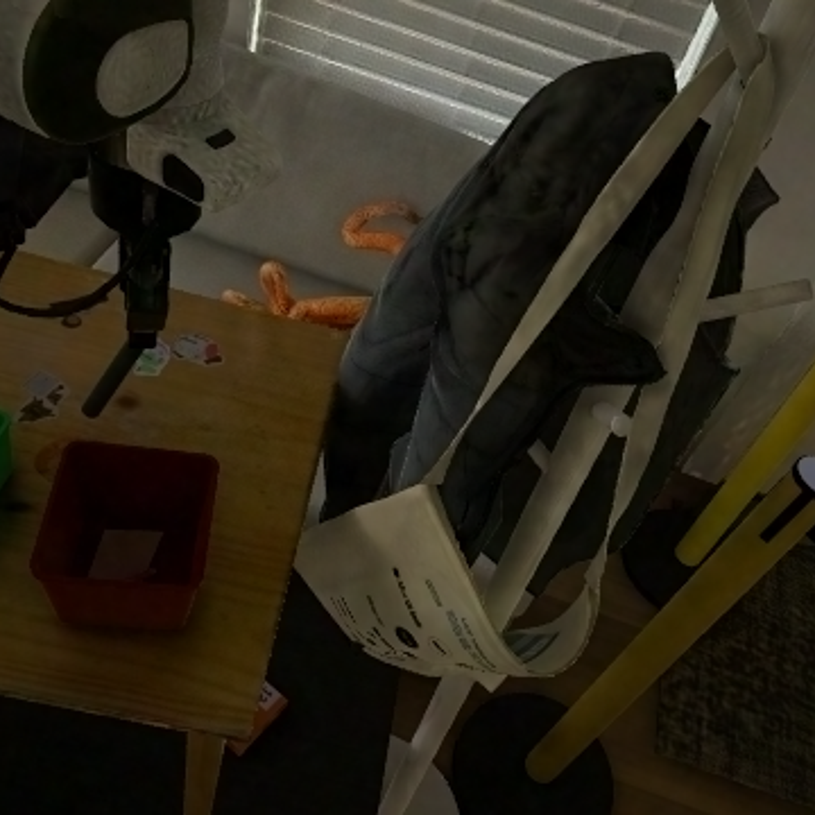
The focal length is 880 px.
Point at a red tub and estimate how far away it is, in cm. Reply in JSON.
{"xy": [57, 560], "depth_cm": 73.5}
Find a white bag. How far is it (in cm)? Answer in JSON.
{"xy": [422, 625], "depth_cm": 88.3}
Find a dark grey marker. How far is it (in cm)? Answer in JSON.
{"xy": [109, 379], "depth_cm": 72.3}
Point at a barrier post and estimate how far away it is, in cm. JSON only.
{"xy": [546, 773], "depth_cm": 163.3}
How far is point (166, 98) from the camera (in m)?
0.47
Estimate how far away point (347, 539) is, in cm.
94.0
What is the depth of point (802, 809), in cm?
180.7
